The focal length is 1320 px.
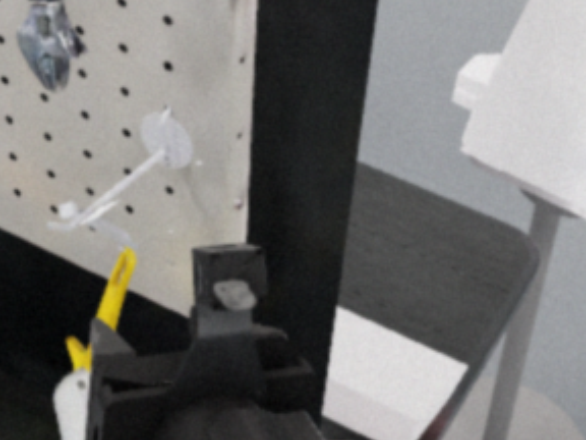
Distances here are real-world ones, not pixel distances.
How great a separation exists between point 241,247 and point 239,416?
0.242ft

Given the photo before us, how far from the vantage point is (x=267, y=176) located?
792mm

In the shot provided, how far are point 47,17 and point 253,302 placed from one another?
0.158 metres

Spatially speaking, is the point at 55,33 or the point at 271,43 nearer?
the point at 55,33

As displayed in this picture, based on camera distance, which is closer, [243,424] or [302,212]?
[243,424]

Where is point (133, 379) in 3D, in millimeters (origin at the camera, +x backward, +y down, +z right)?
(-602, 71, -71)

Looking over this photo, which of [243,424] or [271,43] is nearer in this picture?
[243,424]

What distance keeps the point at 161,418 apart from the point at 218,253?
0.288 ft

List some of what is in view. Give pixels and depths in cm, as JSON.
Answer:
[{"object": "white box", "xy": [385, 375], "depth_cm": 108.7}]

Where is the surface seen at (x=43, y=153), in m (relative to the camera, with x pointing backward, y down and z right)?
(-0.805, -0.040, -0.150)

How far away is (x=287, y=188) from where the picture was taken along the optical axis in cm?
78.7

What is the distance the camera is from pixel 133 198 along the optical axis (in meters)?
0.785

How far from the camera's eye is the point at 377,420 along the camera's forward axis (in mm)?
1080

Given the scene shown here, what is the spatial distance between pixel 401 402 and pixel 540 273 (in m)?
0.687

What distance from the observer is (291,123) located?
754 mm

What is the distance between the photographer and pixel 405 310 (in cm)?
120.7

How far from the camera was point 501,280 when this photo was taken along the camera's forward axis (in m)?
1.242

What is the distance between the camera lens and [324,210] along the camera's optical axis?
776mm
